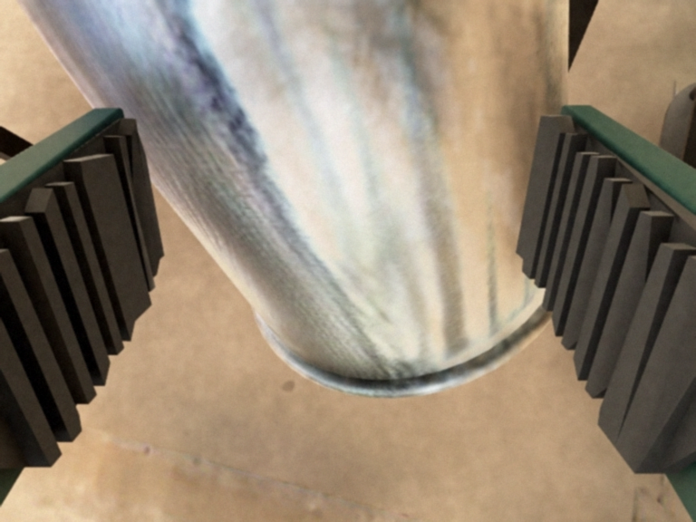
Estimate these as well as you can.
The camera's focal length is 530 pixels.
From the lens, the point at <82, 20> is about 7.0 cm away.
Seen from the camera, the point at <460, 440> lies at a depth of 94.3 cm.
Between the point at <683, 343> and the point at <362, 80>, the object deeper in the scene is the point at <362, 80>.
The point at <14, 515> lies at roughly 105.9 cm from the camera.
